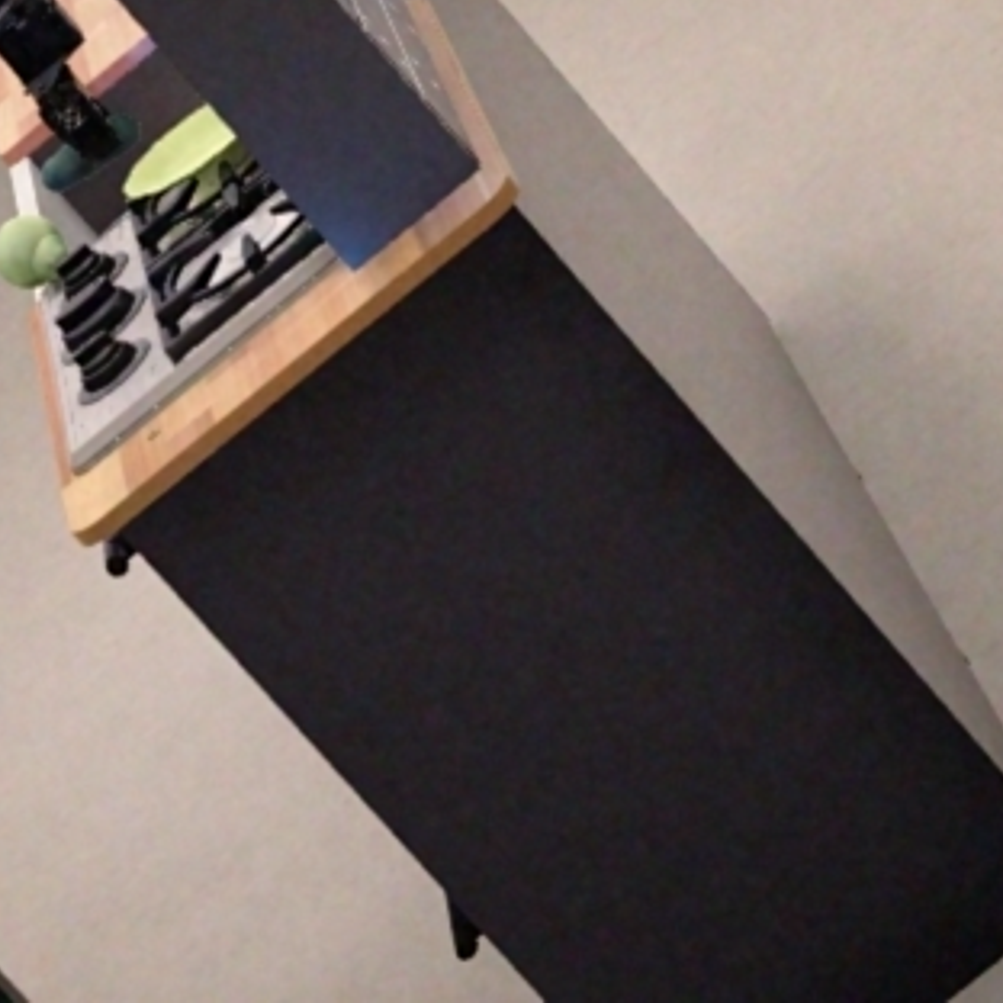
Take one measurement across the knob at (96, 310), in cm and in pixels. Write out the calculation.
Physical size ≈ 4.4 cm
Edges: (64, 343), (121, 286)
Size in the image = sqrt((121 - 64)^2 + (343 - 286)^2) = 81 px
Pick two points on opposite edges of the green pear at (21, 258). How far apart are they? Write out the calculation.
Physical size ≈ 4.1 cm
Edges: (3, 277), (54, 226)
Size in the image = sqrt((54 - 3)^2 + (277 - 226)^2) = 72 px
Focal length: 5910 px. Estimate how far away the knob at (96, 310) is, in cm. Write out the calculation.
Distance = focal length * physical size / size in the image = 5910 * 4.4 / 81 = 321.0 cm
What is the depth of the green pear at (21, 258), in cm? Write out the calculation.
Distance = focal length * physical size / size in the image = 5910 * 4.1 / 72 = 336.5 cm
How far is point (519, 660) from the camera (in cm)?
310.4
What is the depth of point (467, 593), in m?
3.090
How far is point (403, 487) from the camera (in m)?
3.070
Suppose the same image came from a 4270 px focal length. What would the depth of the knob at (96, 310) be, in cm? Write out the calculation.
Distance = focal length * physical size / size in the image = 4270 * 4.4 / 81 = 232.0 cm
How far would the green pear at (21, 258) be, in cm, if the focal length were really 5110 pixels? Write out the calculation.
Distance = focal length * physical size / size in the image = 5110 * 4.1 / 72 = 291.0 cm
